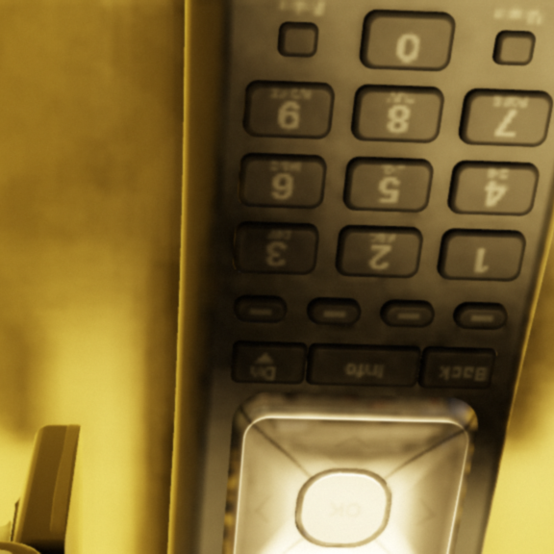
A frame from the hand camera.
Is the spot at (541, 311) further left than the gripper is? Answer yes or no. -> No.
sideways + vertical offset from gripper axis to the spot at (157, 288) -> 2.7cm to the left, 2.6cm up.
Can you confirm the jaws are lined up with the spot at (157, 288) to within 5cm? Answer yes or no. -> Yes.
